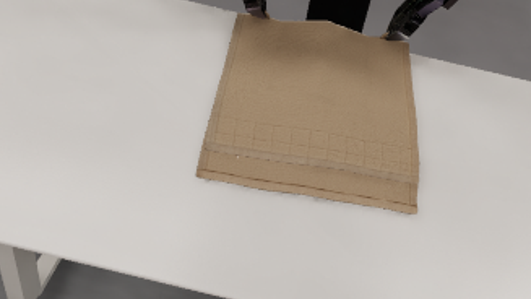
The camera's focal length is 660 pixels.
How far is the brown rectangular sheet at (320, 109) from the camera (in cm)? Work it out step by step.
Physical size: about 33.7 cm
Edges: (216, 93), (417, 125)
Apparent size = sqrt((417 - 216)^2 + (125 - 93)^2) = 204 px
Distance = focal length * physical size / apparent size = 660 * 33.7 / 204 = 109.0 cm
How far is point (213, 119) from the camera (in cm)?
102.6
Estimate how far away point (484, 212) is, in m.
0.984
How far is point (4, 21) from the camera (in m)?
1.124
